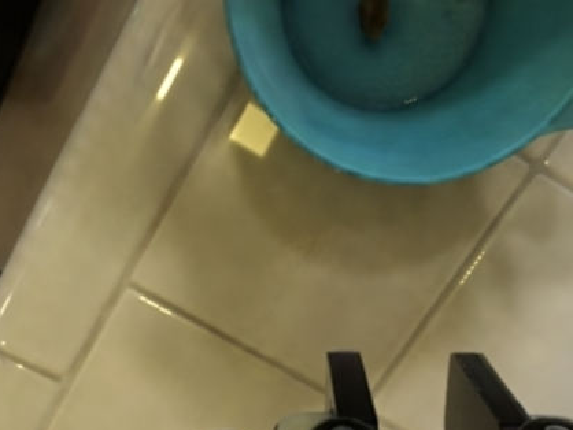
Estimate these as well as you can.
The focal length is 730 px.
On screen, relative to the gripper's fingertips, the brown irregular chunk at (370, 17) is higher.
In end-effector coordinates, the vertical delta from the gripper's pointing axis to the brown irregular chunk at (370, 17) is 3.4 in up.
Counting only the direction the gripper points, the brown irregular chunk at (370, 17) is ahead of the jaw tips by 3.5 in.
